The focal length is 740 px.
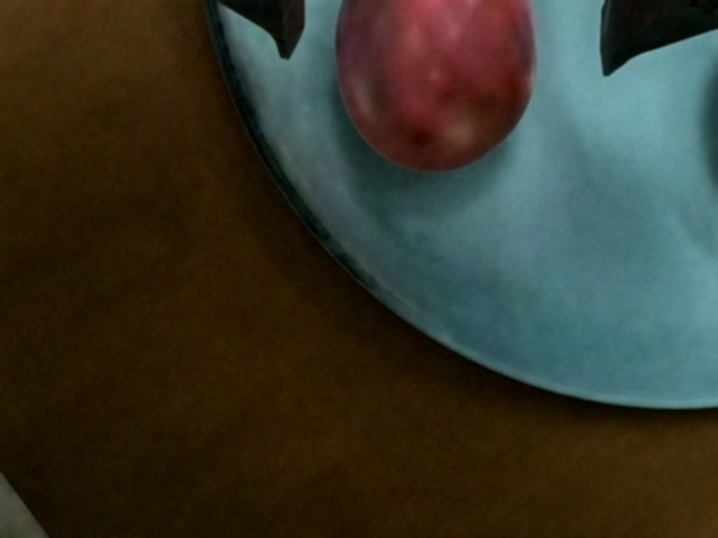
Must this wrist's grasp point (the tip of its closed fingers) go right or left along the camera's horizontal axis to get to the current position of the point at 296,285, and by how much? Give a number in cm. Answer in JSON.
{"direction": "left", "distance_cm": 3.8}

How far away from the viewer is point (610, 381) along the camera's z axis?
0.654 feet

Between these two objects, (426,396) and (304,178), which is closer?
(304,178)

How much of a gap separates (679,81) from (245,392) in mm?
154

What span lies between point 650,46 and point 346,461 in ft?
0.437

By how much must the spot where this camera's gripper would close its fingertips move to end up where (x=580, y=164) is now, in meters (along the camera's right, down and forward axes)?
(0.044, 0.027, 0.031)

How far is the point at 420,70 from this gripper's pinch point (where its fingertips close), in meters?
0.019

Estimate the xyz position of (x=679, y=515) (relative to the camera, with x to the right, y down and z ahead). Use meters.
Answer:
(0.095, 0.073, 0.221)

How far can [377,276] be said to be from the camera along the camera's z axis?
19.2 centimetres

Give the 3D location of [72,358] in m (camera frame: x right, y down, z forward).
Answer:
(-0.079, 0.025, 0.205)

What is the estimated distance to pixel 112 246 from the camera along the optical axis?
0.676 ft

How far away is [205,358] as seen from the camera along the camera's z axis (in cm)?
20.8

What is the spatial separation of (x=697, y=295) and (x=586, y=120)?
0.060 metres

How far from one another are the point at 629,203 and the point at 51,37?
0.557ft

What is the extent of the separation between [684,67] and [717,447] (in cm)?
11.3

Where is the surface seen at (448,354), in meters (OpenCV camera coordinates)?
(0.026, 0.025, 0.214)

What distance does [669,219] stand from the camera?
0.216 metres

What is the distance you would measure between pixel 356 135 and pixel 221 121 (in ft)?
0.126

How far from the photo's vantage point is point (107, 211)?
0.676 feet

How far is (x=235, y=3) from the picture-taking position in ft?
0.442

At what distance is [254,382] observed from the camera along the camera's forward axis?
210mm

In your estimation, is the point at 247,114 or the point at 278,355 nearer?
the point at 247,114

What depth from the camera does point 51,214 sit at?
0.671ft
